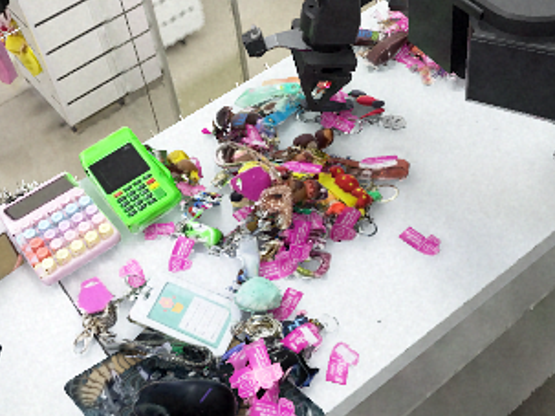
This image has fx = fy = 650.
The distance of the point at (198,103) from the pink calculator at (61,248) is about 1.32 meters.
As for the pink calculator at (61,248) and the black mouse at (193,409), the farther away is the pink calculator.
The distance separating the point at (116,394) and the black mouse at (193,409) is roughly 0.10 meters.
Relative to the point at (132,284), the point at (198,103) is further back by 1.26 meters.
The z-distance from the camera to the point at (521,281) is 1.21 meters.
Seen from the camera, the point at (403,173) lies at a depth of 0.84 meters.
